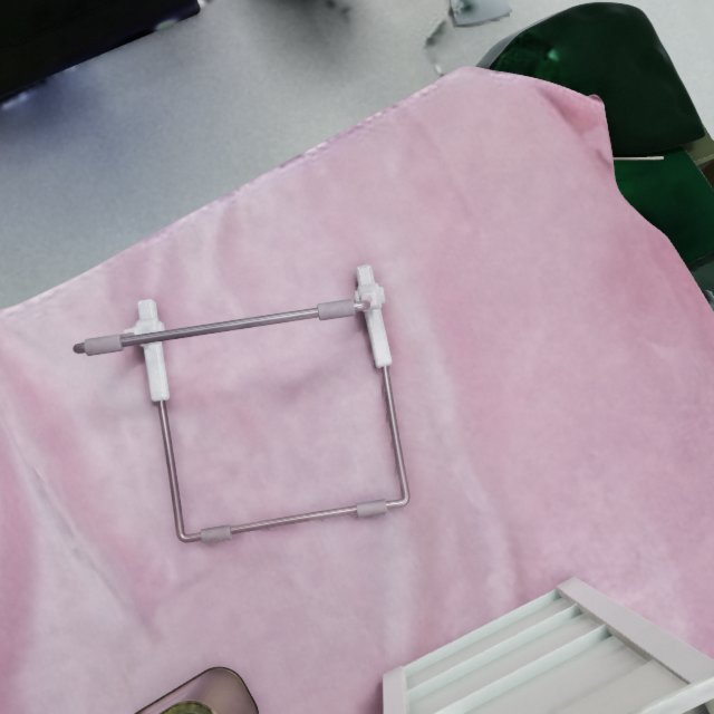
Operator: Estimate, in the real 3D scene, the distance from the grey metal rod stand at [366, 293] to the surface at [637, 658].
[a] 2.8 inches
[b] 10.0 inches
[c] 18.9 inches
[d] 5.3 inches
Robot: b
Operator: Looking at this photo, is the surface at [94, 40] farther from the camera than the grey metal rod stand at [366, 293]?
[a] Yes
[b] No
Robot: a
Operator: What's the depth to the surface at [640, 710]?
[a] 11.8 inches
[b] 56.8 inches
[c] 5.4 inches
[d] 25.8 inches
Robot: a
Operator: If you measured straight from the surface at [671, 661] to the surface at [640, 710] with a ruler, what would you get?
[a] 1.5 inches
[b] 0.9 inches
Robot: a
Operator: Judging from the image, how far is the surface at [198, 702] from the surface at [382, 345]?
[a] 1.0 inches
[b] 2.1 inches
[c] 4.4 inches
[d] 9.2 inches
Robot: d
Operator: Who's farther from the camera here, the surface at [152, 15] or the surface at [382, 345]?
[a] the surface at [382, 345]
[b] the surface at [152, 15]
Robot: b
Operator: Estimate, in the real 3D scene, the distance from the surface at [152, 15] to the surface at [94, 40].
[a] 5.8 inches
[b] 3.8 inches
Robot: b
